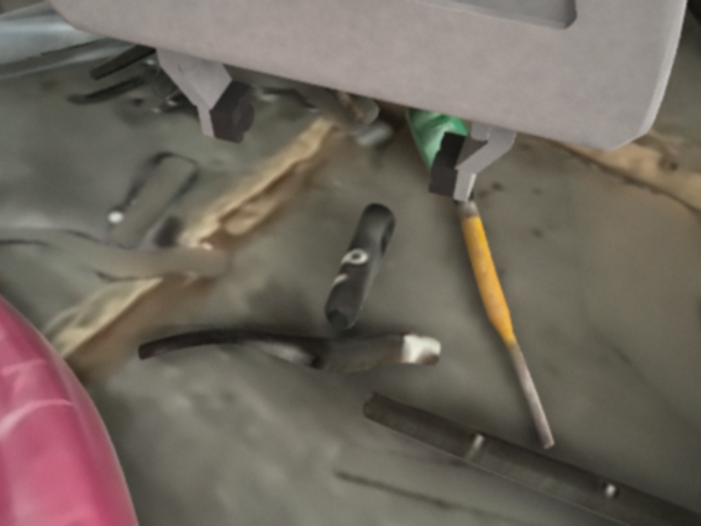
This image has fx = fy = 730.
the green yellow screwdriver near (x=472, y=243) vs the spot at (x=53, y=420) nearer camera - the spot at (x=53, y=420)
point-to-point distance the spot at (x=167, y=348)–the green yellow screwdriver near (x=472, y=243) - 0.157m
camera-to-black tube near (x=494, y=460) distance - 0.293m
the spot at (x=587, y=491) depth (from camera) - 0.287m
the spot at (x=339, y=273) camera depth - 0.338m
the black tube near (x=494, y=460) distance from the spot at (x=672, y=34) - 0.176m
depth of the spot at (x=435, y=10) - 0.200m
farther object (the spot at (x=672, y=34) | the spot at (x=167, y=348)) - the spot at (x=167, y=348)
